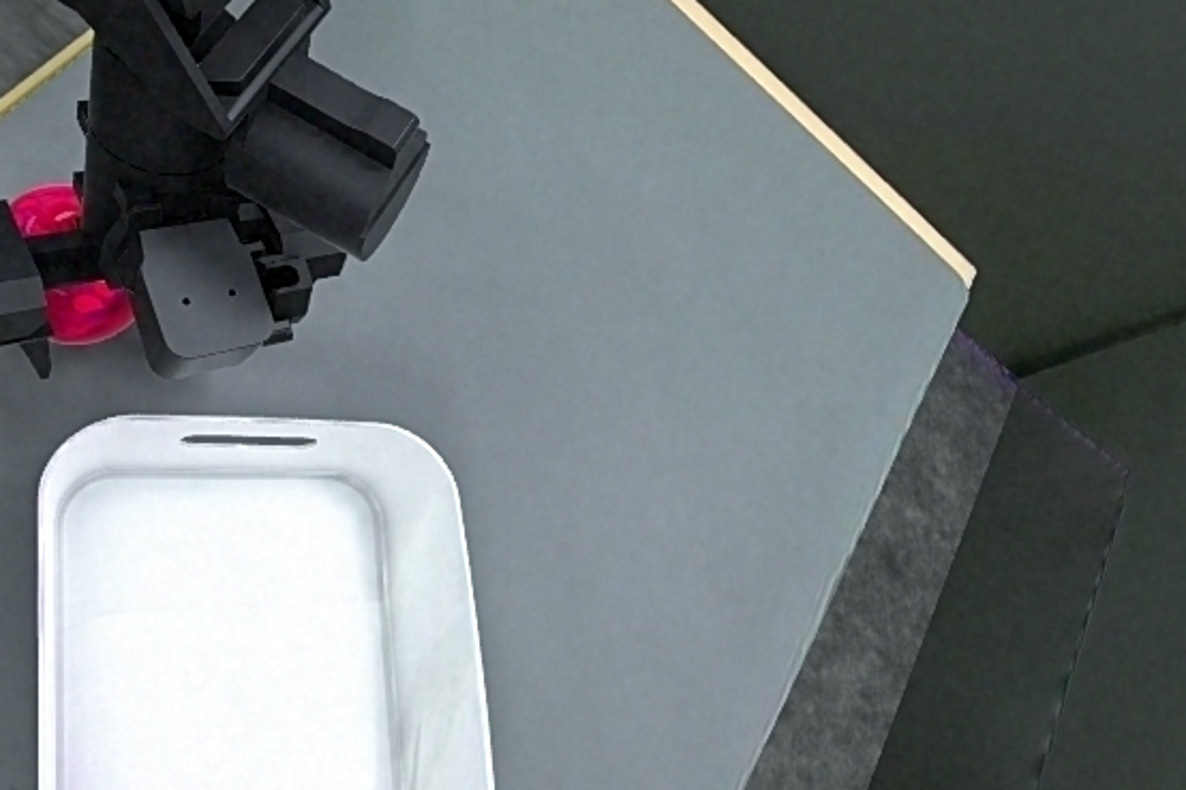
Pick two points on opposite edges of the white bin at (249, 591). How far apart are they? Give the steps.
Actual size ≈ 21.6 cm
Opposite edges: (39, 741), (489, 741)
Size in pixels = 489 − 39 = 450 px
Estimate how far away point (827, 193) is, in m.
0.935
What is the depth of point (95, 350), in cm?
63.1
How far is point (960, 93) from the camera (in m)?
1.805
